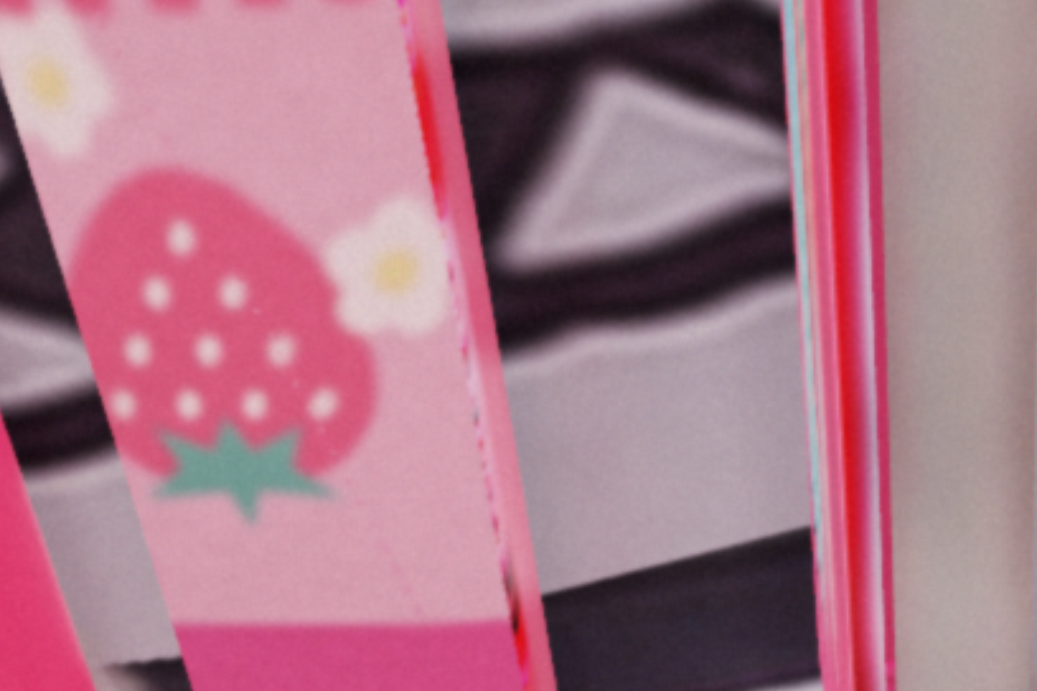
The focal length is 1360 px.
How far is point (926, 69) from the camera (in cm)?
9.4
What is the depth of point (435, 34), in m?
0.147
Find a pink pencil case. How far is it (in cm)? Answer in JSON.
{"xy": [285, 268], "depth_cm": 14.5}
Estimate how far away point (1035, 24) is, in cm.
9.2
